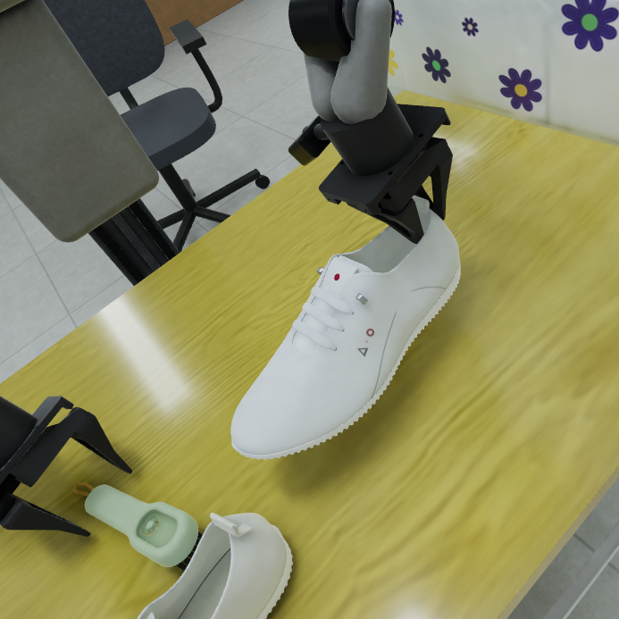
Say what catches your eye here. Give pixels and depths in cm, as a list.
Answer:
- light green shoe brush (157, 539): 45.1 cm
- white shoe (307, 378): 42.0 cm

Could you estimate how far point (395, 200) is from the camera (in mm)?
391

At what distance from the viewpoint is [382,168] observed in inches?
15.30

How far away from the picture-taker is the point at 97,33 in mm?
1811

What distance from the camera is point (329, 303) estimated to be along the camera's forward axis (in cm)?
42.7

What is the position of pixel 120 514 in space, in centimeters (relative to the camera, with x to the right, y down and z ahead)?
(-16.6, 18.0, 50.5)

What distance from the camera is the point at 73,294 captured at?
220.9cm

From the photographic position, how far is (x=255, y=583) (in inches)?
15.59

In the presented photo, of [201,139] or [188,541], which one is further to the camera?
[201,139]

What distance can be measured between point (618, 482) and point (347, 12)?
1.094 m

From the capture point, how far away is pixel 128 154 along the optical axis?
74.7 cm

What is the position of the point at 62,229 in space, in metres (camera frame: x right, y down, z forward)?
(-0.334, -0.113, 0.750)

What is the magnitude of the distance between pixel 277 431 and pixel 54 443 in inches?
8.19

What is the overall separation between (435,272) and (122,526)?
13.78 inches

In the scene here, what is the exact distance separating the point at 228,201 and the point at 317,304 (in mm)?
1922

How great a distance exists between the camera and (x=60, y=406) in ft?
1.614

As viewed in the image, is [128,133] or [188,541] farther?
[128,133]

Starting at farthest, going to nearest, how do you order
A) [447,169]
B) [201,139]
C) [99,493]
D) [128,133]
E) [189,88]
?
[189,88]
[201,139]
[128,133]
[99,493]
[447,169]
